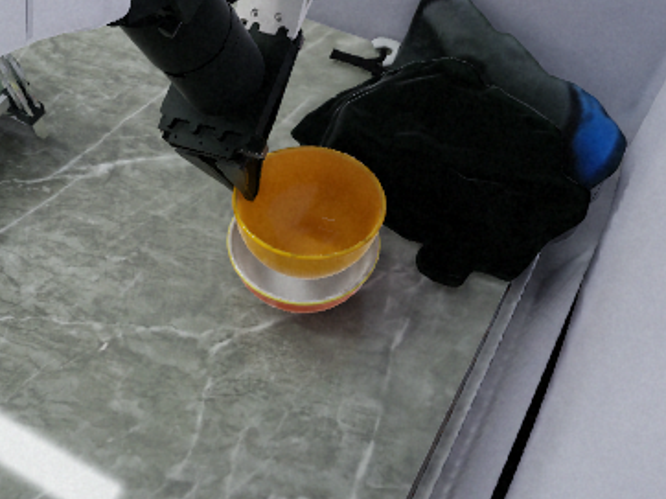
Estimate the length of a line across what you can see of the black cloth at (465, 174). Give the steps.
Physical size ≈ 21.6 cm
Opposite edges: (374, 77), (538, 252)
Size in pixels = √((538 − 374)² + (252 − 77)²) = 240 px
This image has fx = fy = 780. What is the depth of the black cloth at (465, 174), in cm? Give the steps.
Depth = focal length × physical size ÷ size in pixels = 780 × 21.6 ÷ 240 = 70.2 cm
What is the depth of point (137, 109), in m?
0.760
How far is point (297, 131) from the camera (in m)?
0.730
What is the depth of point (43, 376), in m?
0.614
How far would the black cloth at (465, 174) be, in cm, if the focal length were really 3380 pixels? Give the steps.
Depth = focal length × physical size ÷ size in pixels = 3380 × 21.6 ÷ 240 = 304.2 cm
